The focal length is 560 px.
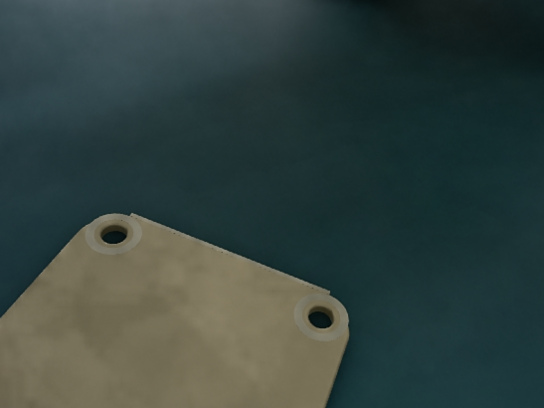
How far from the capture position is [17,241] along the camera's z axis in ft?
0.452

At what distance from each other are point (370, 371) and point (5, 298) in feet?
0.273

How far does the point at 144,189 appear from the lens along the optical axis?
15.5 centimetres

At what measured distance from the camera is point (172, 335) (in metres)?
0.121

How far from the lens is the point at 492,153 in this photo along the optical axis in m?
0.189

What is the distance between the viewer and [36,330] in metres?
0.118

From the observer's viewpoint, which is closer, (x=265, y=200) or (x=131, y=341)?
(x=131, y=341)

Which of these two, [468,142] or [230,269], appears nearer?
[230,269]

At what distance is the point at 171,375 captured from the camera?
0.115 meters

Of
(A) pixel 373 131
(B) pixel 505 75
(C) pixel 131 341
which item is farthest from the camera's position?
(B) pixel 505 75

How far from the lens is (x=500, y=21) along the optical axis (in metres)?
0.262

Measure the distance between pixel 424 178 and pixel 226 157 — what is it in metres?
0.063

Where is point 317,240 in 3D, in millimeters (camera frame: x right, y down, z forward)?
(13, 10, 151)

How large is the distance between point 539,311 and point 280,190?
0.078 m

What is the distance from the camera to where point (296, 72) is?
8.10 inches

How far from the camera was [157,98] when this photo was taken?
18.4 centimetres

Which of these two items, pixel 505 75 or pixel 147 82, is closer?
pixel 147 82

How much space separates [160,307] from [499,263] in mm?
94

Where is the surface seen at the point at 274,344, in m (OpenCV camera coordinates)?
(0.001, 0.031, 0.123)

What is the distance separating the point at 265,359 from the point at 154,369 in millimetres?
23

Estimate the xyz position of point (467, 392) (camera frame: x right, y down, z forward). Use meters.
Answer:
(0.045, 0.044, 0.124)

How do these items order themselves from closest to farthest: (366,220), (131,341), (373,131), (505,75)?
(131,341) → (366,220) → (373,131) → (505,75)

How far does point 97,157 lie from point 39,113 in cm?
2.6
